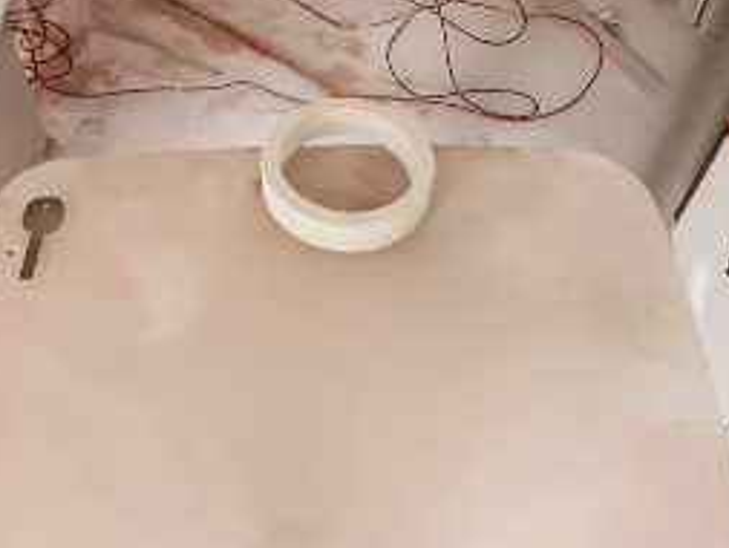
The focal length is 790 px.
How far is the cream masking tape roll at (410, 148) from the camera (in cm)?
41.1
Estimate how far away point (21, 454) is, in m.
0.364
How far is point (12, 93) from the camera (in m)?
1.619
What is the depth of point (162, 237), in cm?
41.2
